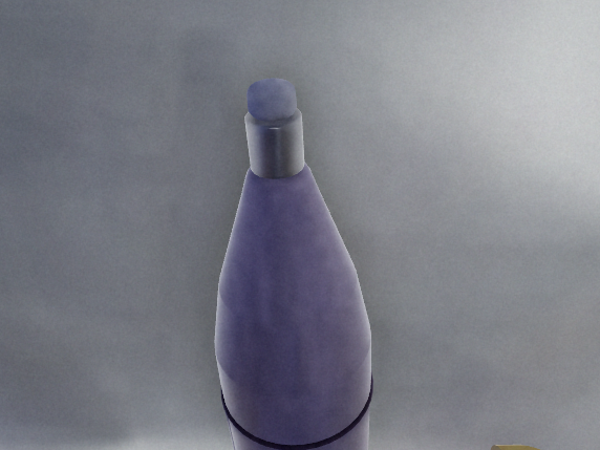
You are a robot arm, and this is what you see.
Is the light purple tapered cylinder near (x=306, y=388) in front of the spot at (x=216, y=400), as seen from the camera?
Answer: Yes.
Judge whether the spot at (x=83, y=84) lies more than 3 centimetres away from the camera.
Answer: Yes.
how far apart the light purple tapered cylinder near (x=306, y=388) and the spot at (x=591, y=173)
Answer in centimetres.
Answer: About 4.8 centimetres.
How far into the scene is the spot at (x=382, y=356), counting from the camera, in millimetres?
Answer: About 90 millimetres.
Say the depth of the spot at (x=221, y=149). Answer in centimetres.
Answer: About 6.7 centimetres.
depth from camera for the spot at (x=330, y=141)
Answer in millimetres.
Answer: About 67 millimetres.
